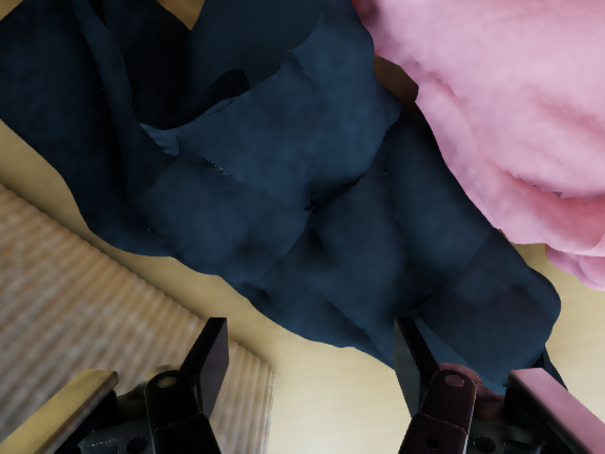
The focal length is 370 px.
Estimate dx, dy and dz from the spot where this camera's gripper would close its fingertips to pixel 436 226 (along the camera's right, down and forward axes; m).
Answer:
(0.054, -0.044, 0.003)

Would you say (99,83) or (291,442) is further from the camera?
(291,442)

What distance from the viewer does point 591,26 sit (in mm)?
89

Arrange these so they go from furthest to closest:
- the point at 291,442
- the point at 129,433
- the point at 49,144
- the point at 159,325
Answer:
the point at 291,442 > the point at 159,325 > the point at 49,144 > the point at 129,433

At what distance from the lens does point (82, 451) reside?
0.326 feet

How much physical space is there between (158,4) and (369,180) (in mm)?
98

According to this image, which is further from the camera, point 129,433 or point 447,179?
point 447,179

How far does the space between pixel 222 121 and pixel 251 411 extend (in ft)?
0.550

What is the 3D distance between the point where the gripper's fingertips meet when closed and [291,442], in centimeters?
17.5

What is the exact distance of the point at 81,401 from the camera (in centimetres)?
9.3

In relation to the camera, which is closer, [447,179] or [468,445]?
[468,445]

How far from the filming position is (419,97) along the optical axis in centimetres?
12.5

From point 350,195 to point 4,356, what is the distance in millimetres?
148

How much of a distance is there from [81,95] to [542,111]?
0.148m

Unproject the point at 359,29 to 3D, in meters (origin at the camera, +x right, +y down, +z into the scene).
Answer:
(0.016, -0.053, 0.099)

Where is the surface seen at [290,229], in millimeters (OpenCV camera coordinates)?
(-5, 1, 161)

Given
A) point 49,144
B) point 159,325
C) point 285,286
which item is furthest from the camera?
point 159,325

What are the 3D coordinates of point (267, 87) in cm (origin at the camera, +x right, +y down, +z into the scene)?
(-1.0, -3.9, 10.4)

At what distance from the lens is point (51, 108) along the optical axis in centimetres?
12.8

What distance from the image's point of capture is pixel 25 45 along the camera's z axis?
117 millimetres

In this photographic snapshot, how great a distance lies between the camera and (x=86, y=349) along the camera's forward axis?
6.65 inches

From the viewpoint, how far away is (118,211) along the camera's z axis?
0.144m

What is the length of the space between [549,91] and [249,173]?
3.70 inches

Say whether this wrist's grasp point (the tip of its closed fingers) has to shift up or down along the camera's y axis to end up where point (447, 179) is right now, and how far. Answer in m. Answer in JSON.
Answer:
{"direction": "up", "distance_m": 0.064}

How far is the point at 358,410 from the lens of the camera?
10.24 inches

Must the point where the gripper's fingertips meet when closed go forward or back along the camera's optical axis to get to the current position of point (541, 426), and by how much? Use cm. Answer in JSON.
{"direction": "back", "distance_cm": 6.9}

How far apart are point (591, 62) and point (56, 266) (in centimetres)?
22.6
